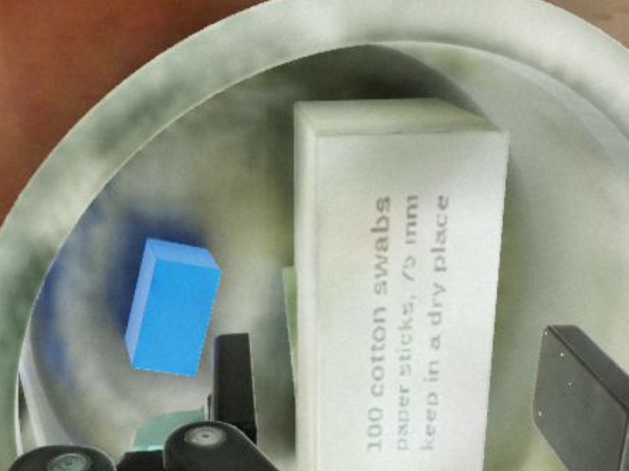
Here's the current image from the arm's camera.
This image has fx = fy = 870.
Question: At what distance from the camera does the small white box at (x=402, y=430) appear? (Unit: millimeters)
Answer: 186

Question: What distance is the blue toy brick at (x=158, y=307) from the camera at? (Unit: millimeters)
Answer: 207

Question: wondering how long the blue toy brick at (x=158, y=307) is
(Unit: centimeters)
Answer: 3.2

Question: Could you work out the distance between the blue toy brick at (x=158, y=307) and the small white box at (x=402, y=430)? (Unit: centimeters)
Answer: 6.4

